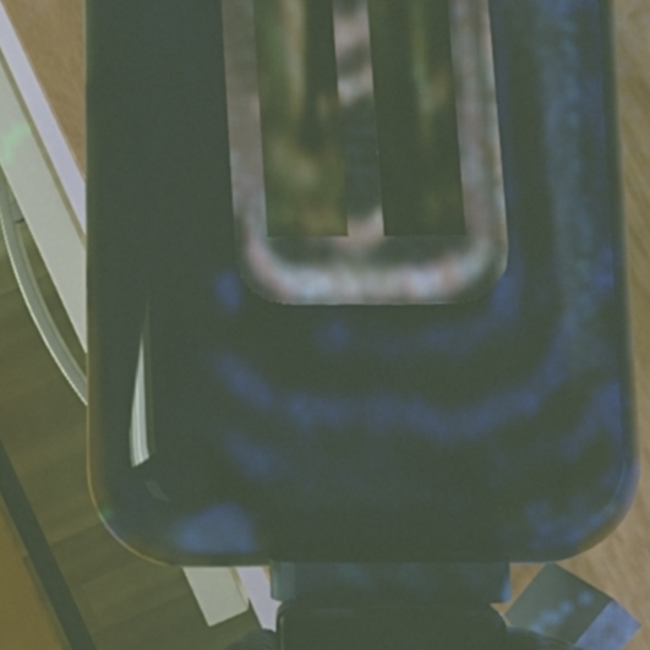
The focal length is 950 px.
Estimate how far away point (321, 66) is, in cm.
15.2
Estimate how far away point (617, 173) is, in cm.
15.4
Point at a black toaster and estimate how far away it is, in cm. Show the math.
Location: (321, 366)
Opposite edges: (85, 280), (630, 276)
Size in the image = sqrt((630 - 85)**2 + (280 - 276)**2) = 545 px
True size ~ 8.7 cm
Depth = focal length * true size / size in the image = 950 * 8.7 / 545 = 15.2 cm
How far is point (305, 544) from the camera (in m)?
0.150
